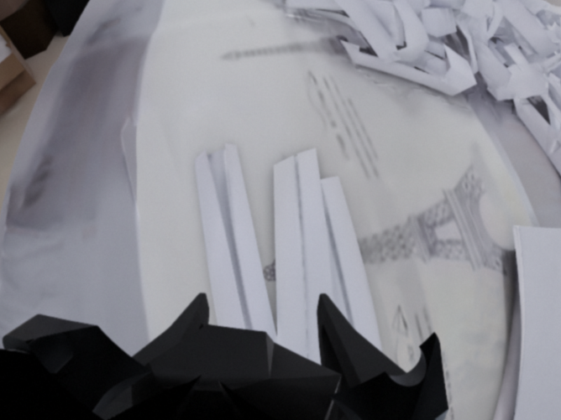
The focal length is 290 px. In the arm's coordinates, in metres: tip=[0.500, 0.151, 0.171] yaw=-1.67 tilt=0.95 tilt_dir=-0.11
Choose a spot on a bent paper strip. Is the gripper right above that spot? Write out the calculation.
Bent paper strip: at (460, 73)
Spot straight below the gripper: (264, 313)
Gap right in the picture ≈ 0.261 m
Gap up in the picture ≈ 0.277 m
Picture right, in the arm's axes = (cos(yaw), sin(yaw)) = (cos(-1.67), sin(-1.67)) = (-0.099, -0.995)
Picture up, in the arm's axes = (-sin(yaw), cos(yaw)) = (0.995, -0.099)
Move = gap right · picture right + gap up · picture up = 0.261 · (-0.099, -0.995) + 0.277 · (0.995, -0.099) = (0.250, -0.287) m
New position = tip + move = (0.500, 0.151) + (0.250, -0.287) = (0.750, -0.136) m
Length of the move = √(0.250² + (-0.287)²) = 0.381 m
Lined up (within 0.02 m)? 0.381 ≥ 0.02, so no
